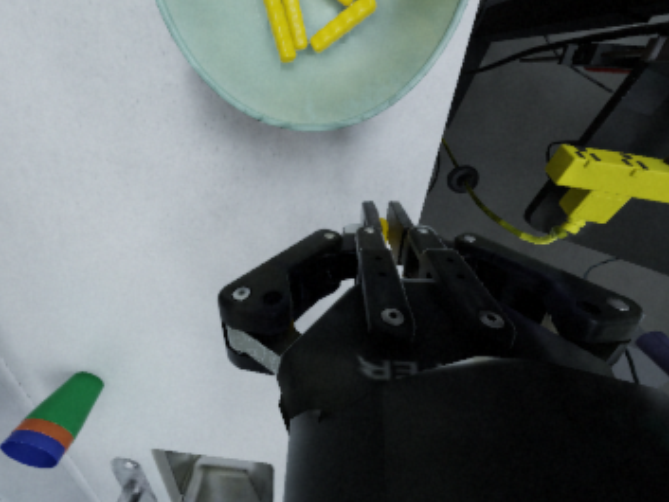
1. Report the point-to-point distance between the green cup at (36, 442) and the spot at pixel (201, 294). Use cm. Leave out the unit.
29.8
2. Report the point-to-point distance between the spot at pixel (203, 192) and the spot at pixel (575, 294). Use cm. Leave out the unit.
30.1
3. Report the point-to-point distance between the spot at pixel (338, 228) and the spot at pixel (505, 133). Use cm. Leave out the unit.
105.8
